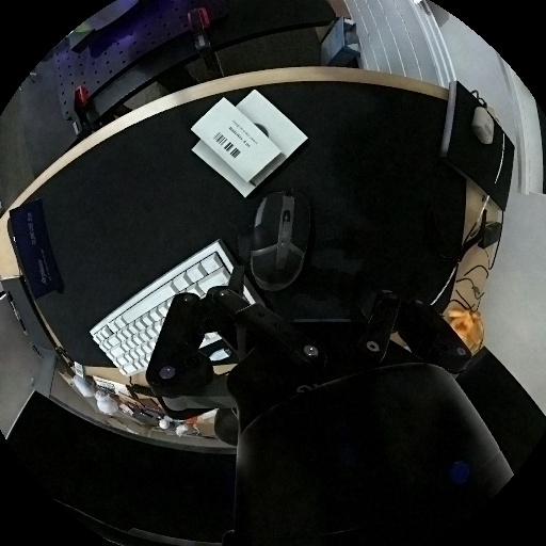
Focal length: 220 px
Of the blue container at (336, 48) and the black mouse at (273, 226), the camera is farther from the blue container.
From the black mouse at (273, 226) to the blue container at (336, 48) it is 87.0 centimeters.
From the look of it, the dark blue case at (35, 255) is 21.0 centimeters from the camera.
Of the small white carton at (251, 160) and the surface at (112, 117), the more distant from the viewpoint is the surface at (112, 117).
The surface at (325, 51) has a depth from the camera of 58.0 centimeters.
Between the surface at (451, 280) and the surface at (149, 70), the one lying at greater depth is the surface at (451, 280).
The surface at (110, 284) has a depth from the camera of 27.7 centimeters.
